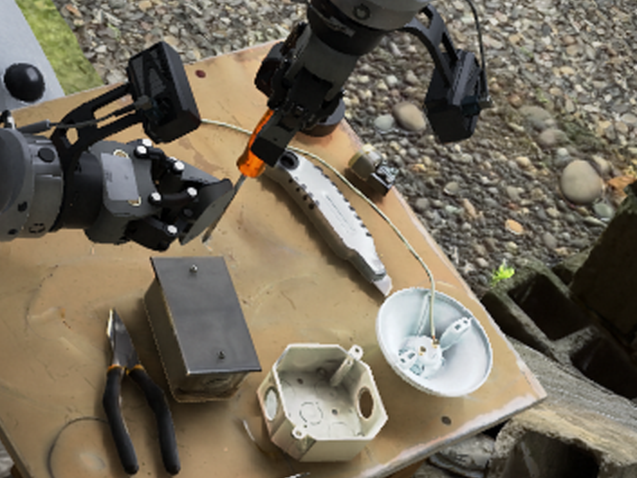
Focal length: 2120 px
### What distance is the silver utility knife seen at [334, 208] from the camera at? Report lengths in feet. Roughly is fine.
approx. 6 ft

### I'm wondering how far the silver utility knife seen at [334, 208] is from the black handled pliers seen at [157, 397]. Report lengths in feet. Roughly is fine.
approx. 1 ft

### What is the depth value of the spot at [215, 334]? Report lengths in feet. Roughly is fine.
approx. 5 ft

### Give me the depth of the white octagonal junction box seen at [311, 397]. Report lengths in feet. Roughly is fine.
approx. 6 ft

